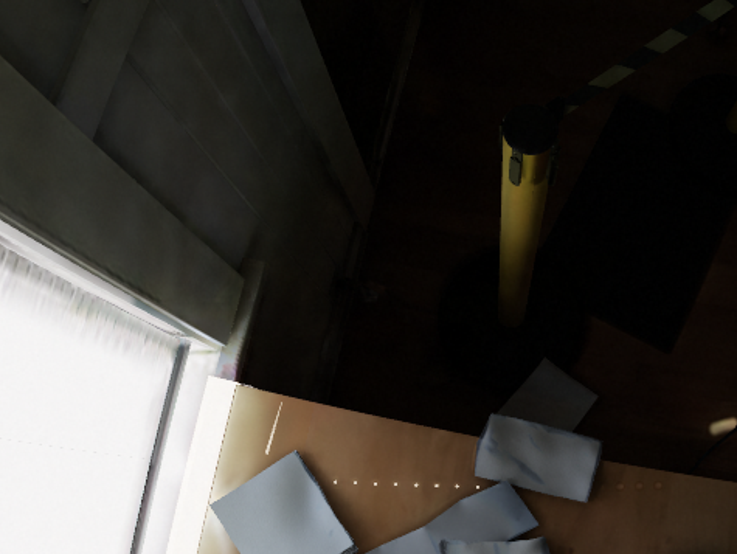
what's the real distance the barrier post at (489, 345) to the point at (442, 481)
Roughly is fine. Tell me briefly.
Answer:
About 0.8 m apart.
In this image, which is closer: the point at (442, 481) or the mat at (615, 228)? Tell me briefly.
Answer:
Should be the point at (442, 481).
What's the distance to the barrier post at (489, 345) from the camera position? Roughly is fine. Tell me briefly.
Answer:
Its depth is about 1.7 m.
